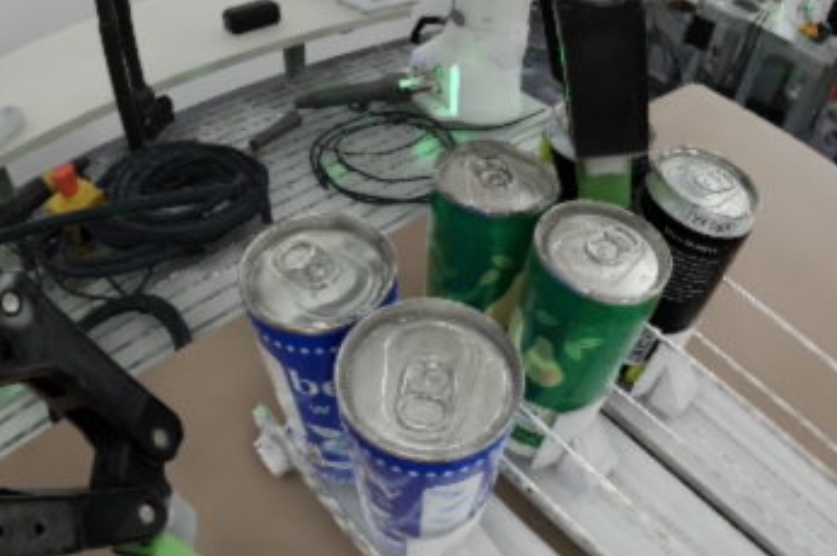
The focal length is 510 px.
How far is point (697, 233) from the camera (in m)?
0.198
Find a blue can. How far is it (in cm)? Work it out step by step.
Position in the image: (448, 380)
Opposite edges: (346, 442), (522, 398)
Size in pixels = √((522 − 346)² + (442 − 398)²) = 181 px
Physical size ≈ 4.9 cm
Distance = focal length × physical size / size in pixels = 510 × 4.9 / 181 = 13.8 cm
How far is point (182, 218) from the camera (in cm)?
49.2
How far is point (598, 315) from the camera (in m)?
0.163
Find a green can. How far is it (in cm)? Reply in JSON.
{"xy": [589, 308], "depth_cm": 16.3}
